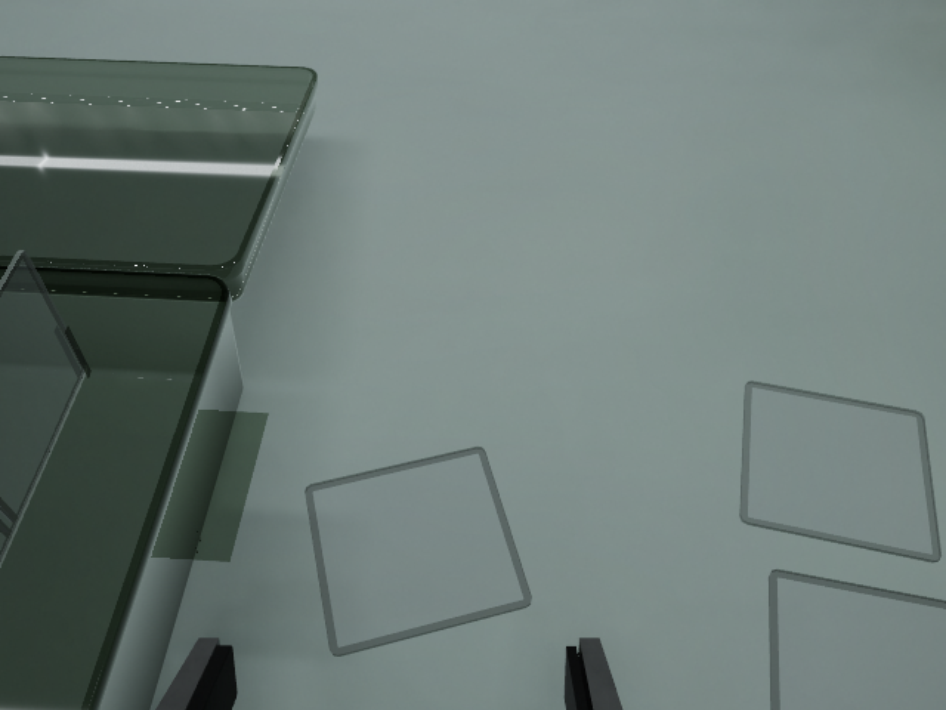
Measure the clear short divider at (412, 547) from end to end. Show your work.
Physical span ≈ 5.1 cm
Edge pixels: (317, 572), (508, 522)
Span in pixels = √((508 − 317)² + (572 − 522)²) = 197 px
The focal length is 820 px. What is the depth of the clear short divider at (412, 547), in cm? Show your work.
Distance = focal length × physical span / span in pixels = 820 × 5.1 / 197 = 21.2 cm
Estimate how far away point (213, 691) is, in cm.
15.2
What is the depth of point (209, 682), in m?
0.153
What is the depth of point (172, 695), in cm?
14.9
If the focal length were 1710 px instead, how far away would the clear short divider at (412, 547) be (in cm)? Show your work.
Distance = focal length × physical span / span in pixels = 1710 × 5.1 / 197 = 44.3 cm
